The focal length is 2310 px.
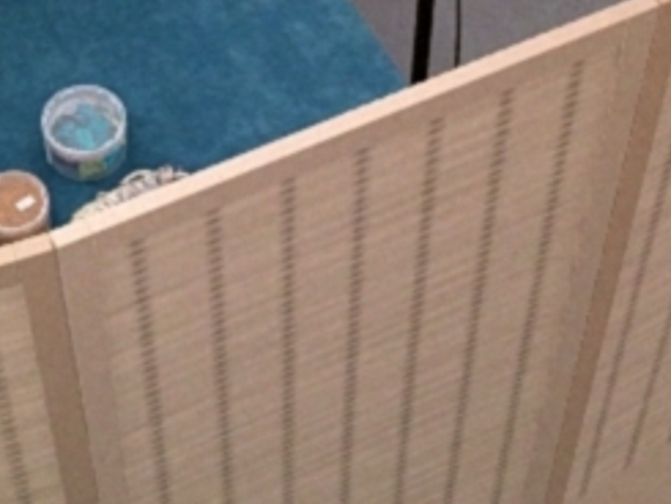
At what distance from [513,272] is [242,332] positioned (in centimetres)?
27.4

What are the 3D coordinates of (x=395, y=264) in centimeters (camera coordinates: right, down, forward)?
(4.9, 1.0, 187.2)

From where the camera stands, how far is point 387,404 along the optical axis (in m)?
2.091

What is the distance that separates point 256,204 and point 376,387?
0.406 metres

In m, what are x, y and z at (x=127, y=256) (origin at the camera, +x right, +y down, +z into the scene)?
(-0.150, 0.003, 1.662)

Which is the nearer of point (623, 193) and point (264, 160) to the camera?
point (264, 160)

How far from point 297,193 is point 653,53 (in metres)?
0.300

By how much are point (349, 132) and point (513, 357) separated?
539mm

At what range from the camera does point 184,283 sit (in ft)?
5.691

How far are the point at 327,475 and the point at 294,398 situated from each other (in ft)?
0.627

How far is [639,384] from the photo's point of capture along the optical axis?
2.373 m

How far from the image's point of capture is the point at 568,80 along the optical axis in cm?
175.7

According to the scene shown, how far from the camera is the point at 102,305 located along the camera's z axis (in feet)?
5.588

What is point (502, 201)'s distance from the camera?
187.0 centimetres

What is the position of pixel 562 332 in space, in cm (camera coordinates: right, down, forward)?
(20.9, 7.4, 212.9)

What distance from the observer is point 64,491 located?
1.919 metres

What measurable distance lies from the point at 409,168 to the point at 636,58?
19.3cm

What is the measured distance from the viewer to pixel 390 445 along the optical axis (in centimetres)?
217.1

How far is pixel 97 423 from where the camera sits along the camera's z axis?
72.40 inches
